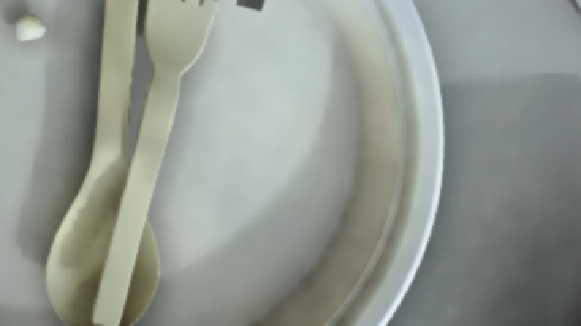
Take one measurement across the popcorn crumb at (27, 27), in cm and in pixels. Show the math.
Actual size ≈ 1.0 cm
Endpoints: (15, 34), (42, 20)
Apparent size = √((42 − 15)² + (34 − 20)²) = 30 px
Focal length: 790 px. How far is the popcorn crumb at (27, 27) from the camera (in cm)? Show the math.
Distance from the camera = focal length × actual size ÷ apparent size = 790 × 1.0 ÷ 30 = 26.3 cm
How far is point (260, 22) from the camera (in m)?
0.302
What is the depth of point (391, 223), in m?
0.282
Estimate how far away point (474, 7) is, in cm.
31.8
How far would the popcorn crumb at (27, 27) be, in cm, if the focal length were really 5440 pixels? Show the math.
Distance from the camera = focal length × actual size ÷ apparent size = 5440 × 1.0 ÷ 30 = 181.3 cm
